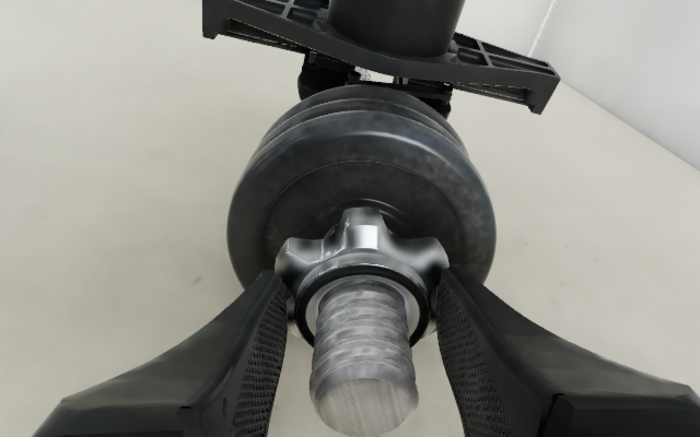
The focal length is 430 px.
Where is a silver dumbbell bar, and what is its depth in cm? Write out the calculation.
Location: (377, 343)
Edges: (311, 358), (412, 358)
Size in the image = 412 − 311 = 101 px
True size ≈ 2.3 cm
Depth = focal length × true size ÷ size in the image = 430 × 2.3 ÷ 101 = 9.8 cm
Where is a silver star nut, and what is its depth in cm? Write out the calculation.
Location: (353, 239)
Edges: (282, 278), (440, 276)
Size in the image = √((440 − 282)² + (278 − 276)²) = 158 px
True size ≈ 4.4 cm
Depth = focal length × true size ÷ size in the image = 430 × 4.4 ÷ 158 = 12.0 cm
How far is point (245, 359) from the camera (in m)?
0.08
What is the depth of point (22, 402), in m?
0.13
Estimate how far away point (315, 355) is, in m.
0.10
